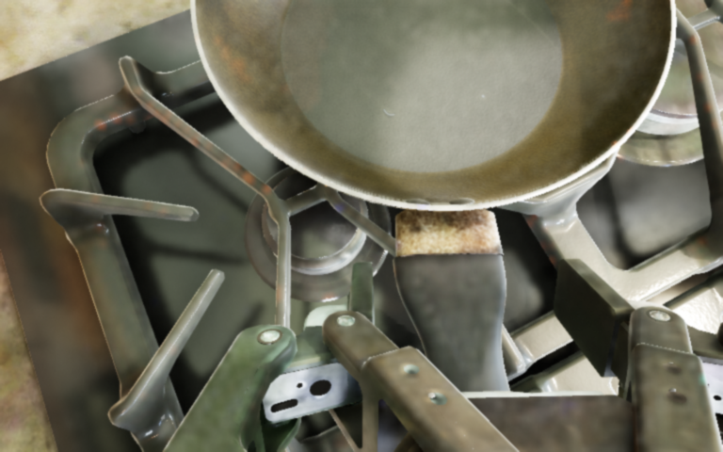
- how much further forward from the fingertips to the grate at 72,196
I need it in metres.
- 0.051 metres
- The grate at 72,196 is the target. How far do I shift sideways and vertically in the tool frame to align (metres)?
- left 0.168 metres, up 0.016 metres
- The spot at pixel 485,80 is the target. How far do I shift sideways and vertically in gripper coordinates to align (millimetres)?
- right 23 millimetres, up 64 millimetres
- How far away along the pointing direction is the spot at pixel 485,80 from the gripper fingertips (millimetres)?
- 86 millimetres
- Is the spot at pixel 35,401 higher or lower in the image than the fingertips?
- lower
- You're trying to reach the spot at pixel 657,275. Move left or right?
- right
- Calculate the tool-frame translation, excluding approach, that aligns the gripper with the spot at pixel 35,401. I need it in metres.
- left 0.206 metres, down 0.093 metres
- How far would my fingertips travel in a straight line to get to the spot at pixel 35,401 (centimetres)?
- 23.0 centimetres
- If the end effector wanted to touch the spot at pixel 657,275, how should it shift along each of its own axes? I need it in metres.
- right 0.110 metres, down 0.027 metres, forward 0.061 metres
